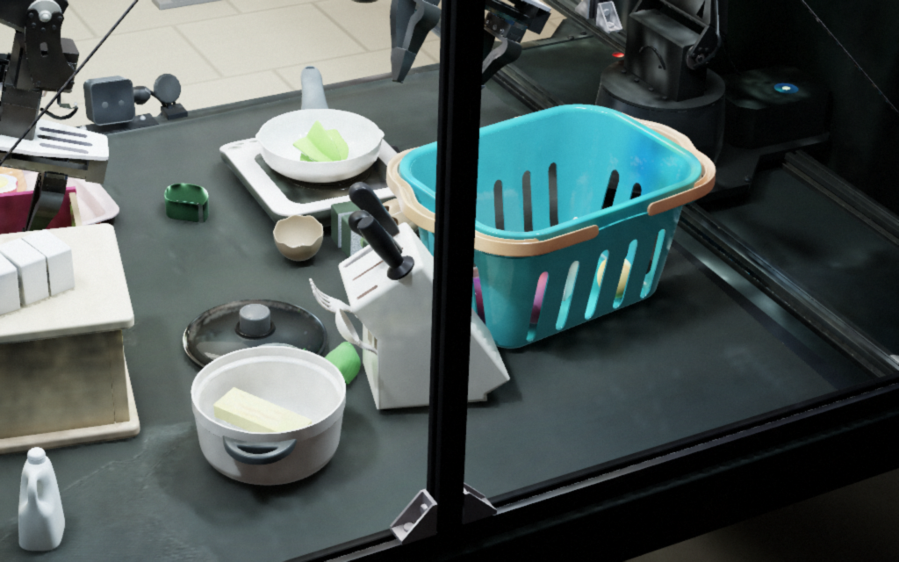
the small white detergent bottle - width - 3 cm
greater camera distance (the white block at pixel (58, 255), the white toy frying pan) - the white toy frying pan
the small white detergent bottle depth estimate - 121 cm
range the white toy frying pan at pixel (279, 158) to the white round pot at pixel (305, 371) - 32 cm
